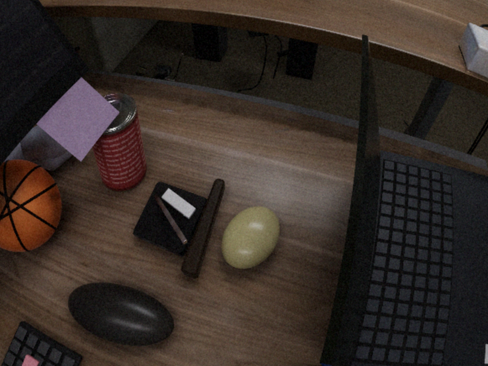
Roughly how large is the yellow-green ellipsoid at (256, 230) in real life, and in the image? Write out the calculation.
Actual size ≈ 7.7 cm
Opposite edges: (226, 261), (274, 213)
Size in pixels = sqrt((274 - 226)^2 + (261 - 213)^2) = 68 px
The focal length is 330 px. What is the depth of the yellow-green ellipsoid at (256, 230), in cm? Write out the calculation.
Distance = focal length * actual size / size in pixels = 330 * 7.7 / 68 = 37.4 cm
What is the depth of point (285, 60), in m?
1.722
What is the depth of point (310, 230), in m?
0.391
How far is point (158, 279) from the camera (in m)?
0.366
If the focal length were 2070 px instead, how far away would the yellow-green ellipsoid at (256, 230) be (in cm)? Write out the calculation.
Distance = focal length * actual size / size in pixels = 2070 * 7.7 / 68 = 234.4 cm
